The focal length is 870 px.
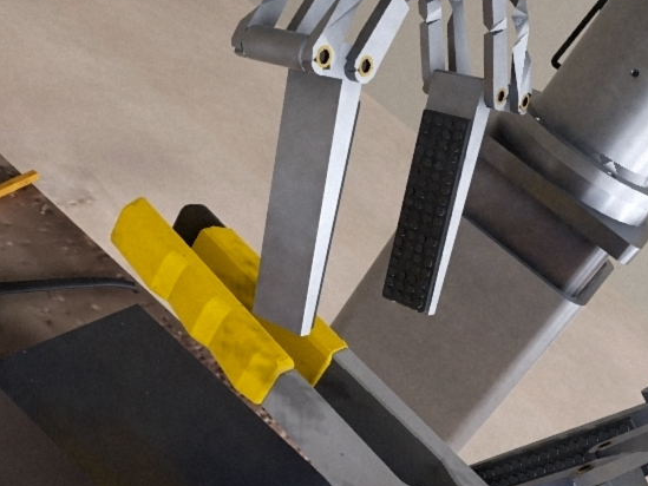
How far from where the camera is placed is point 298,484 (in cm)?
38.6

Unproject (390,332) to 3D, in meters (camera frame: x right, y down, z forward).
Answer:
(0.050, 0.067, 0.652)

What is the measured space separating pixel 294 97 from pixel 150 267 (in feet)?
0.373

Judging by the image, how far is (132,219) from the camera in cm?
34.5

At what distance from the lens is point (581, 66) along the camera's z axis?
0.578 meters

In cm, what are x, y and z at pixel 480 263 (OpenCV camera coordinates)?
(11.1, 1.5, 60.6)

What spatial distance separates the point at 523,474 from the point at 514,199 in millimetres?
311

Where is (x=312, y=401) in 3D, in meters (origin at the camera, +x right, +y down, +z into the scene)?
(-0.004, 0.057, 0.311)

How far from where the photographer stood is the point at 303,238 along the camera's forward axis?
10.33 inches

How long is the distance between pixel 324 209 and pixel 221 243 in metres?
0.107

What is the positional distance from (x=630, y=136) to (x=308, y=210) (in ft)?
1.227

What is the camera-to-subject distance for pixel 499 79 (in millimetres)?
302

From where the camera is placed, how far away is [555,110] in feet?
1.934

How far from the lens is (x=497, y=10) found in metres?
0.289

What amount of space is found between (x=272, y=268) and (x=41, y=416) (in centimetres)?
13.2

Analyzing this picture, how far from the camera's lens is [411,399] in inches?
25.78

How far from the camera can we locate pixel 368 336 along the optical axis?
0.661m
